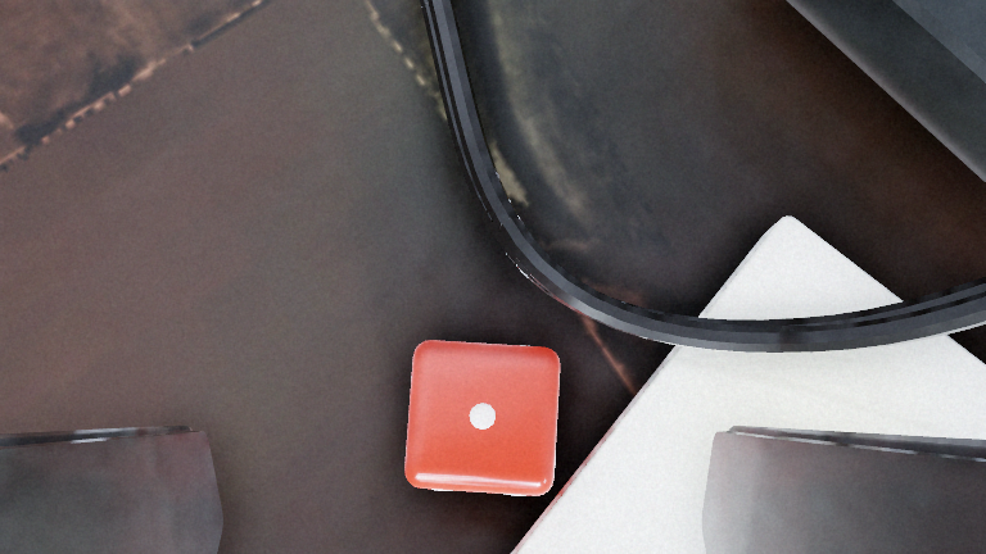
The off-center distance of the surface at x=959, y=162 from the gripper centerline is 5.6 centimetres to the right.
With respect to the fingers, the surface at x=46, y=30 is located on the left.
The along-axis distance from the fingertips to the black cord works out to 4.4 centimetres.
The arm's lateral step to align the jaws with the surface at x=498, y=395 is 0.3 centimetres to the right.
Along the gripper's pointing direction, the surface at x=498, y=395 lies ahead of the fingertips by 1.4 centimetres.
